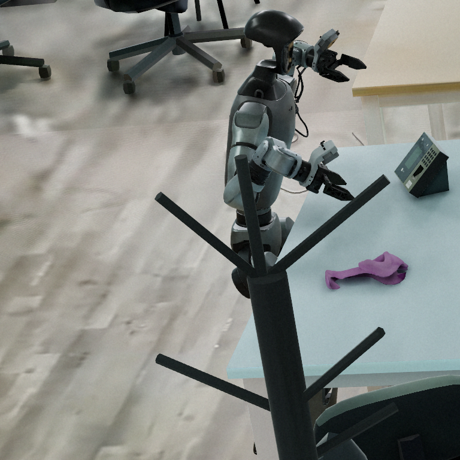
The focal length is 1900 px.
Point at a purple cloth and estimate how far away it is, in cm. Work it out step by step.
Pixel: (367, 269)
Opposite edges: (325, 272), (407, 266)
Size in the image = √((407 − 325)² + (272 − 266)²) = 82 px
True size ≈ 18.9 cm
Distance = focal length × true size ÷ size in the image = 1900 × 18.9 ÷ 82 = 437.9 cm
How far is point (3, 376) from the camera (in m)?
5.839
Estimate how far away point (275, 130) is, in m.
4.537
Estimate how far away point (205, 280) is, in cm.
626.0
